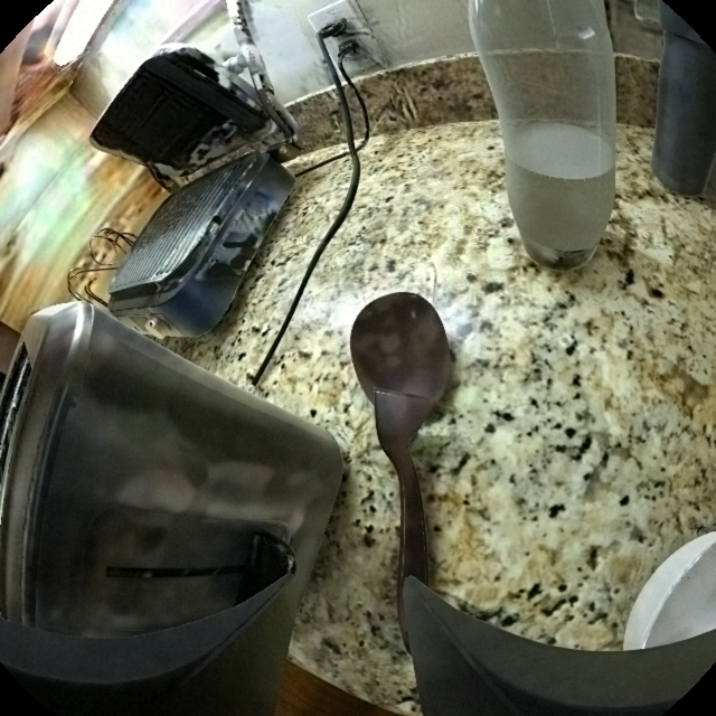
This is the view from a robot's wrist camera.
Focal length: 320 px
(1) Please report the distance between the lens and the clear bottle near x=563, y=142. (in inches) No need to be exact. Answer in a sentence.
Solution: The clear bottle near x=563, y=142 sits 5 inches from the camera.
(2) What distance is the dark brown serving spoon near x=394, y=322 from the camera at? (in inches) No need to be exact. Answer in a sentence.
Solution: The distance from the camera to the dark brown serving spoon near x=394, y=322 comes out to 9 inches.
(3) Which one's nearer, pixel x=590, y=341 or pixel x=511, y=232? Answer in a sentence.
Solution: Weighing pixel x=590, y=341 against pixel x=511, y=232 for camera distance, the nearer is pixel x=590, y=341.
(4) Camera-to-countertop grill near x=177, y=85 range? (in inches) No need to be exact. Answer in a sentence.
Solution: In this image, the depth of the countertop grill near x=177, y=85 is roughly 10 inches.
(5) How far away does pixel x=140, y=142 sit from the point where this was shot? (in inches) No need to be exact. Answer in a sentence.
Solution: Pixel x=140, y=142 sits 14 inches from the camera.
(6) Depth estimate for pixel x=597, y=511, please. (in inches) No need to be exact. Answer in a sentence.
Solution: The scene depth at pixel x=597, y=511 is 6 inches.
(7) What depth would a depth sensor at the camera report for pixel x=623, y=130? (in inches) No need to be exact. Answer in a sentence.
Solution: In this image, the depth of pixel x=623, y=130 is roughly 9 inches.
